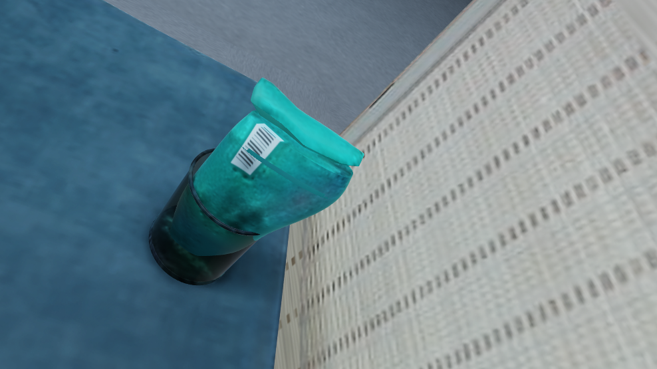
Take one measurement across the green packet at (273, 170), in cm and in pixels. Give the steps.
Actual size ≈ 9.5 cm
Edge pixels: (224, 137), (327, 207)
Apparent size = sqrt((327 - 224)^2 + (207 - 137)^2) = 125 px
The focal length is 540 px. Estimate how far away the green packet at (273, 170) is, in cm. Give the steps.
Depth = focal length * actual size / apparent size = 540 * 9.5 / 125 = 41.0 cm
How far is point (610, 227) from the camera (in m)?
0.371
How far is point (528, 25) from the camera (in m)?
0.487
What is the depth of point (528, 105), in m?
0.460
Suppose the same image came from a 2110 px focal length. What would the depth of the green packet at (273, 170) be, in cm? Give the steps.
Depth = focal length * actual size / apparent size = 2110 * 9.5 / 125 = 160.4 cm
